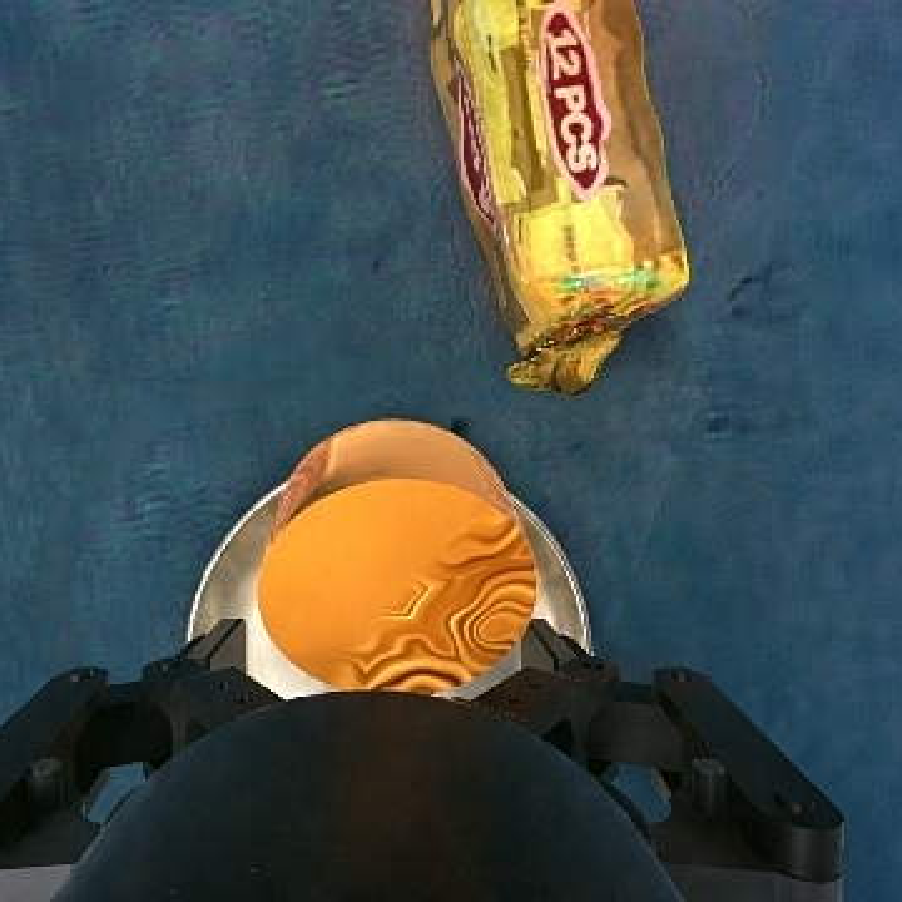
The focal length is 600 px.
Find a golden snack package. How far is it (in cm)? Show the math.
Position in the image: (580, 83)
Edge pixels: (466, 206), (666, 166)
Size in the image = √((666 - 466)² + (206 - 166)²) = 204 px
Real size ≈ 6.3 cm
Depth = focal length × real size / size in the image = 600 × 6.3 / 204 = 18.5 cm
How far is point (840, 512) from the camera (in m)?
0.217
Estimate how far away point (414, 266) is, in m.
0.216
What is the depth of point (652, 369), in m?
0.216
